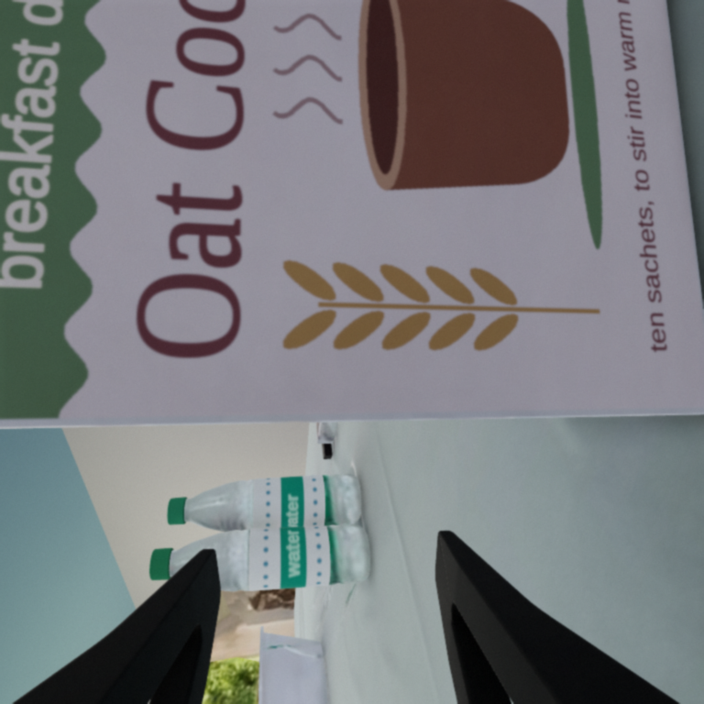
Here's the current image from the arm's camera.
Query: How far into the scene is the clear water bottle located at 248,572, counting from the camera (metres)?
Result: 0.478m.
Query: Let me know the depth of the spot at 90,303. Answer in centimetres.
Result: 9.4cm.
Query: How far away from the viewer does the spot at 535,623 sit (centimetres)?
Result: 6.7cm.
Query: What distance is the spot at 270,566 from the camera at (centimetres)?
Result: 48.3cm.
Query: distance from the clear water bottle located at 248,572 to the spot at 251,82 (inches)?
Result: 18.8in.
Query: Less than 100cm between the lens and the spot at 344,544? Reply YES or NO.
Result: YES.
